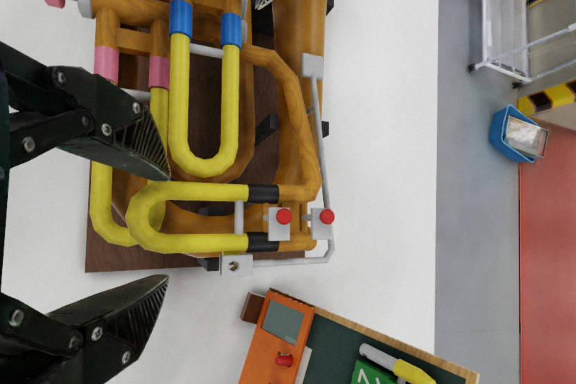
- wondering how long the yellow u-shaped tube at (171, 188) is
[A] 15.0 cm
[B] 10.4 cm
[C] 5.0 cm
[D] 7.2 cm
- D
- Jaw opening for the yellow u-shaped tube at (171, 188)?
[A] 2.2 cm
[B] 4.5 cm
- B
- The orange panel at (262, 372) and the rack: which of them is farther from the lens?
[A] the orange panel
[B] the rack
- B
